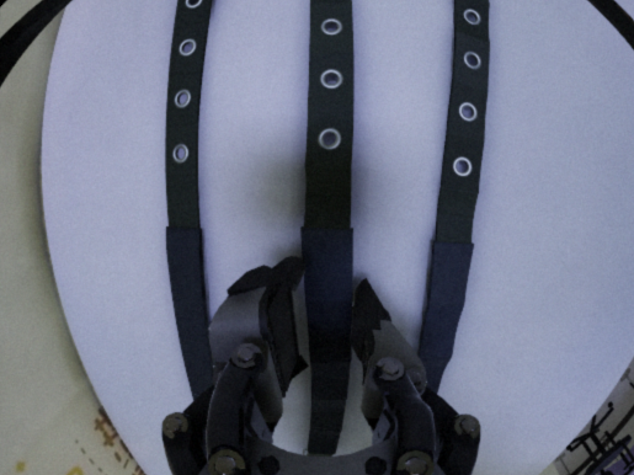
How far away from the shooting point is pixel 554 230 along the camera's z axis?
127 millimetres

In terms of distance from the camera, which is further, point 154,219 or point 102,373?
point 102,373

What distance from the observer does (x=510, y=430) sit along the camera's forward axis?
0.18 m

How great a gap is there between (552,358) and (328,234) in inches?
8.32

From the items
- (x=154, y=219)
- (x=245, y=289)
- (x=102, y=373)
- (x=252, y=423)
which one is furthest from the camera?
(x=102, y=373)

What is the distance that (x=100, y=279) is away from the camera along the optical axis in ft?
0.49

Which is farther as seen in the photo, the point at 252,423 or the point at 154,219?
the point at 154,219

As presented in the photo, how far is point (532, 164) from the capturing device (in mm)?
118

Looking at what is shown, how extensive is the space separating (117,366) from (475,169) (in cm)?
27.8

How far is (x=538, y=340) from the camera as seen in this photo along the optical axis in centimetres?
14.9

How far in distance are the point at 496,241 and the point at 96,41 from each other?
0.26m

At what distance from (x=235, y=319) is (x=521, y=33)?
0.20 m

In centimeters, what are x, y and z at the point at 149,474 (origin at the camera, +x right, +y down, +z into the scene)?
(-23.5, 31.8, 23.8)

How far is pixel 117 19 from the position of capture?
10.2 centimetres

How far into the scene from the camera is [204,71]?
0.11 meters

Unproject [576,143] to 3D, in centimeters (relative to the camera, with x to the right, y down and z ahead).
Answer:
(15.4, -6.0, 11.1)

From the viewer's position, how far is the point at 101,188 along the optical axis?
132 mm
